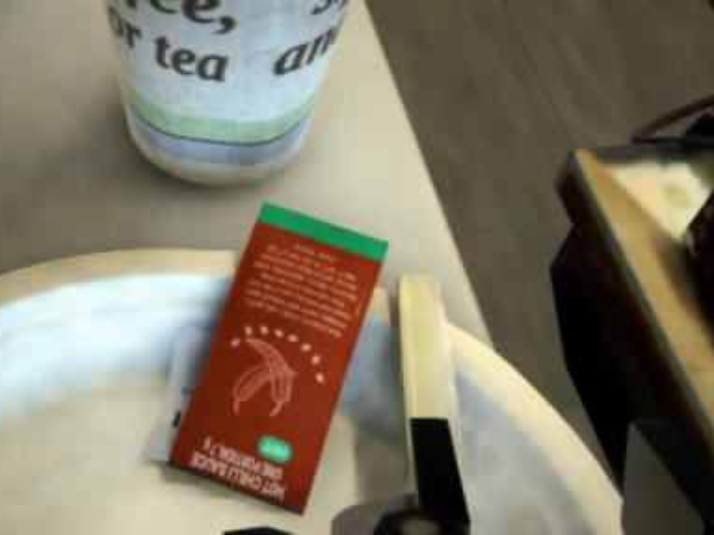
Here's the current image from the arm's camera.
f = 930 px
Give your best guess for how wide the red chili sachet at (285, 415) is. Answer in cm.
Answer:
About 3.5 centimetres
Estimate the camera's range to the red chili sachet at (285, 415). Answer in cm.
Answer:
About 23.8 centimetres
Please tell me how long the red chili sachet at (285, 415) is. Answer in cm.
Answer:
About 7.6 centimetres
